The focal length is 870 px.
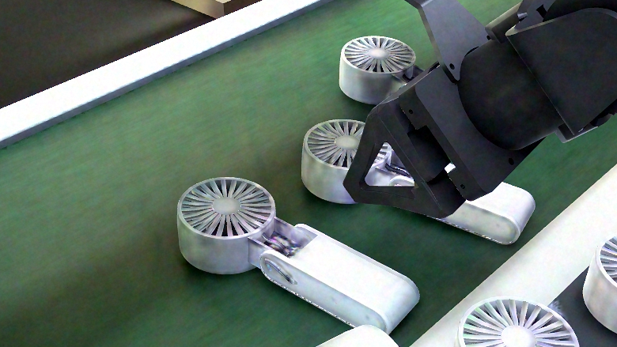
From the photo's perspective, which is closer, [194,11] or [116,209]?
[116,209]

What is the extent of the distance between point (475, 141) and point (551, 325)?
0.411 ft

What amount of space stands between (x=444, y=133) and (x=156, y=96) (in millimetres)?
431

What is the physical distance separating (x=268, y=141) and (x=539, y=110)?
34.6 centimetres

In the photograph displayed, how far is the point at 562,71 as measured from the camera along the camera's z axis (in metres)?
0.383

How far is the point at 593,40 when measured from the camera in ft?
1.206

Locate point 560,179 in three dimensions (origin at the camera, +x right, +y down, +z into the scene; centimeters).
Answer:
(19.4, 0.5, 67.2)

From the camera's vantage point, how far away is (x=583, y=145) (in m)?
0.713

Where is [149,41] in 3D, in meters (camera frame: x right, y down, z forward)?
(-0.168, -0.140, 0.931)

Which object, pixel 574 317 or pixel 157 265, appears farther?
pixel 157 265

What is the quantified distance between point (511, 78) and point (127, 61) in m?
0.508

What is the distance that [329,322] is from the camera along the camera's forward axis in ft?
1.793

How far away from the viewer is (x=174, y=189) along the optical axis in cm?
67.3

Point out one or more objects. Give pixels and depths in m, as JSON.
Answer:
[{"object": "white fan", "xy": [225, 222], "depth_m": 0.587}]

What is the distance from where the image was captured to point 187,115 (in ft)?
2.519

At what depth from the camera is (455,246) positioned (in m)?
0.607

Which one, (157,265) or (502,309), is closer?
(502,309)

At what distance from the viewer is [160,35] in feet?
3.092
